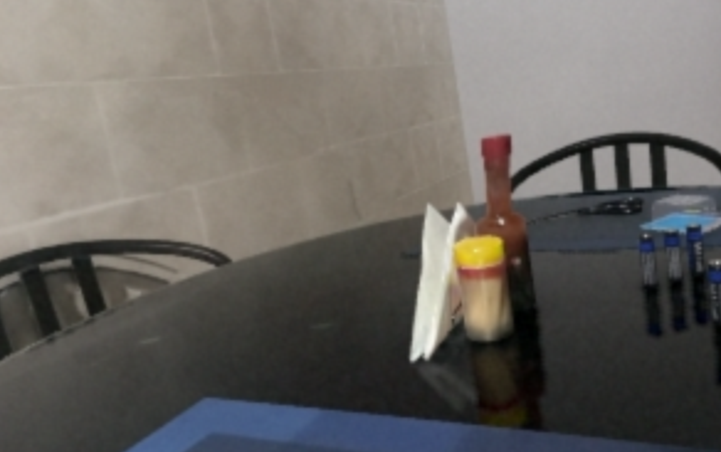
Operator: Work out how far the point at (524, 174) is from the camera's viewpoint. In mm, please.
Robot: I'd estimate 1189 mm.
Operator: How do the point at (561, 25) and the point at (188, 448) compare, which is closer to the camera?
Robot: The point at (188, 448) is nearer the lens.
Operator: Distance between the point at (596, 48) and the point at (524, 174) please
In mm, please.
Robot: Around 1027 mm, point to point.
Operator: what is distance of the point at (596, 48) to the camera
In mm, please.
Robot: Maybe 1944 mm.
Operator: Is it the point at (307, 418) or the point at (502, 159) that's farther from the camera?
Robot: The point at (502, 159) is further away.
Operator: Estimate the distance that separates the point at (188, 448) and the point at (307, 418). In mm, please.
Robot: Estimated: 78 mm.
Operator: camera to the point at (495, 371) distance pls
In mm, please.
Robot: Estimated at 440 mm.
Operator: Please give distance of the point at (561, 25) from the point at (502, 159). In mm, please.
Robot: About 1714 mm.
